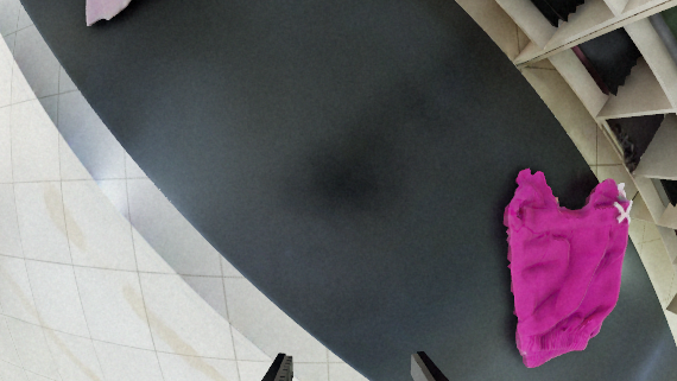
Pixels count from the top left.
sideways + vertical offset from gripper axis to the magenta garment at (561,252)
21.8 centimeters to the right, 3.9 centimeters up
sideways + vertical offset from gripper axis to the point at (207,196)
12.8 centimeters to the left, 9.8 centimeters up
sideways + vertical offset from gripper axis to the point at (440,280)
9.2 centimeters to the right, 1.8 centimeters up
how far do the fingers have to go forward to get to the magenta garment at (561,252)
14.0 centimeters
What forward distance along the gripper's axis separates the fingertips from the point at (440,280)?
16.3 centimeters
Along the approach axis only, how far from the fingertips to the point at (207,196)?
14.0 centimeters
